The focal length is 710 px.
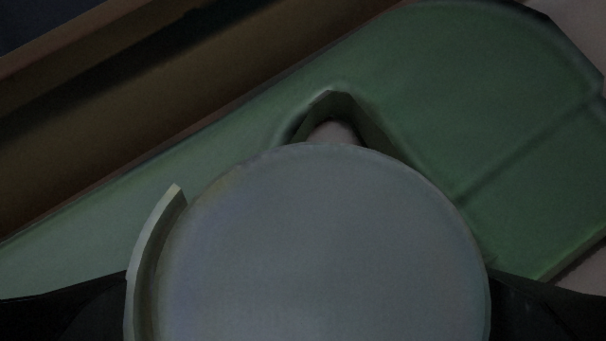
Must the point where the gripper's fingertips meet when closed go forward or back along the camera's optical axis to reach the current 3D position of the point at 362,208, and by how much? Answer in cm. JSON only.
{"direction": "back", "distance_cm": 1.8}

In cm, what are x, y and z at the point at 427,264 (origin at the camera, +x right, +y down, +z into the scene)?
(1.5, 1.2, 8.8)

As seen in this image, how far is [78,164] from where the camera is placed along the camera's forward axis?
163 mm

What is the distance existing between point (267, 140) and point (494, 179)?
0.167 ft

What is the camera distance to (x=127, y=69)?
151 millimetres

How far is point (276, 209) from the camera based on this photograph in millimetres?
91

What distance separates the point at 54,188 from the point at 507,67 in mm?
108

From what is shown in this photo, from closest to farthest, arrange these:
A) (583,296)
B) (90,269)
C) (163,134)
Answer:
(583,296) → (90,269) → (163,134)

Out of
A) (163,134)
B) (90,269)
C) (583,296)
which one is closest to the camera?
(583,296)

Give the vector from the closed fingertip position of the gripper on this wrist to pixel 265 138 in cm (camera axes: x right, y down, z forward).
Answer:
(-1.0, -2.5, 5.2)

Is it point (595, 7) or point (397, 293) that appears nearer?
point (397, 293)

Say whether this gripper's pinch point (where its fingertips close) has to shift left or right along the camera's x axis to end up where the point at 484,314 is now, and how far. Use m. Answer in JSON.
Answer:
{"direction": "right", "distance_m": 0.021}

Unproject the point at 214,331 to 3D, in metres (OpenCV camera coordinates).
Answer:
(-0.011, 0.019, 0.085)

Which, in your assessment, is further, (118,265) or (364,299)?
(118,265)

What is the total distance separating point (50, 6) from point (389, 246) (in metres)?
0.154

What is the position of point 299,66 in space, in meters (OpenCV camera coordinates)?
(-0.001, -0.027, 0.184)

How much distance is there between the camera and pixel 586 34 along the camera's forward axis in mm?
187

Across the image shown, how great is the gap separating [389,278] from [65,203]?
0.106m

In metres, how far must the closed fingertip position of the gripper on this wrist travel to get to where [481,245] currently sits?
0.049

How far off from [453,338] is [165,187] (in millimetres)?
86

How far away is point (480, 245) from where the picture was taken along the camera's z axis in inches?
5.66

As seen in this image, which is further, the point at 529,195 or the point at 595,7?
the point at 595,7

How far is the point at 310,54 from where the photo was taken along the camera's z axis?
0.185m

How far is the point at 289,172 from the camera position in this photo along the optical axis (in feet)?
0.306

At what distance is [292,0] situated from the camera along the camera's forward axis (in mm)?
167

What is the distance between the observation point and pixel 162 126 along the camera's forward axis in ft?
0.561
